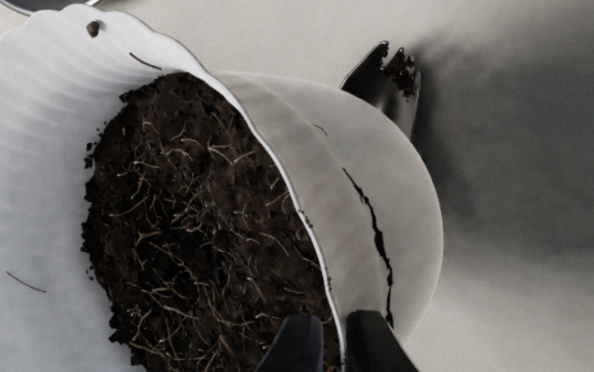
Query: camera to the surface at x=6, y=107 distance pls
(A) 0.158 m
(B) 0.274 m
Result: A
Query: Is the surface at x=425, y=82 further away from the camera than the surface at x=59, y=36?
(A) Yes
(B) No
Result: A
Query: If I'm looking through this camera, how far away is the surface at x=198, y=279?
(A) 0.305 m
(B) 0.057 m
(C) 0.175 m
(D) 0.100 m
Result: C
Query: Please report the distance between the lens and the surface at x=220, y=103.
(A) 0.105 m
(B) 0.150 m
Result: B
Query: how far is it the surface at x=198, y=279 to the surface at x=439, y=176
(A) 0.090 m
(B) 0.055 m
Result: A
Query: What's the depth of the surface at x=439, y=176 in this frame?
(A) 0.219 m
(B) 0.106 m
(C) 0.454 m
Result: A
